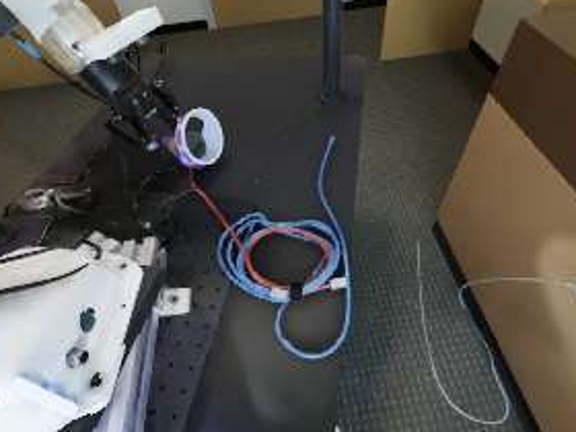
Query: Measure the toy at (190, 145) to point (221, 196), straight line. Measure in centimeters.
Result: 11.8 cm
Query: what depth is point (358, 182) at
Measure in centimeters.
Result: 149.1 cm
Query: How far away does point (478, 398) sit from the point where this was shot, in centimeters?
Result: 87.5 cm
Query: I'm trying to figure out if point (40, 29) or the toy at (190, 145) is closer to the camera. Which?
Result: Point (40, 29)
